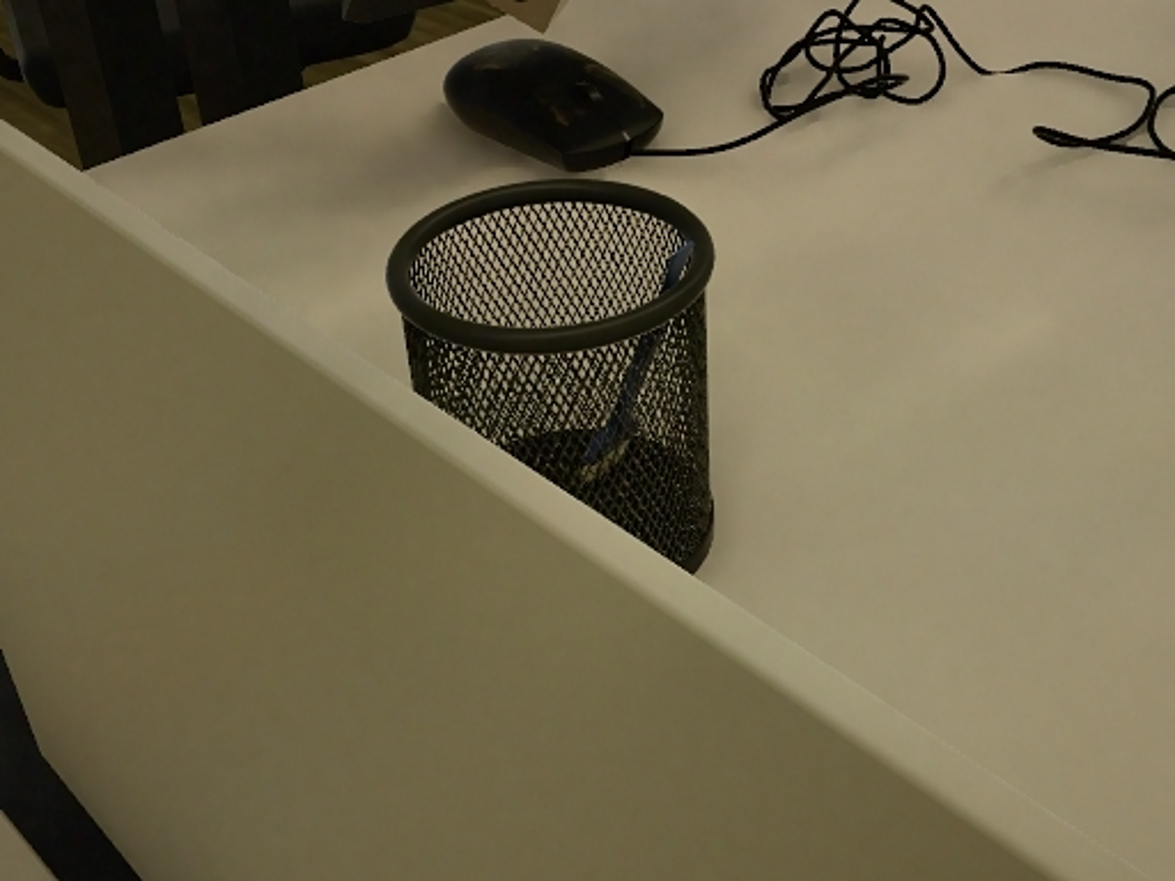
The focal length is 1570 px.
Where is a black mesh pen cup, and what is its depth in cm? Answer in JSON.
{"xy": [694, 528], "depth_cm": 47.0}
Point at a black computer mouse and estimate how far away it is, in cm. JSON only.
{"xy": [549, 81], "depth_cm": 68.6}
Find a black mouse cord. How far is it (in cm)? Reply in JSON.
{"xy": [772, 111], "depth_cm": 70.7}
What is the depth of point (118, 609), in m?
0.34
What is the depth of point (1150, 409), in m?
0.51
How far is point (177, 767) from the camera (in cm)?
36.5
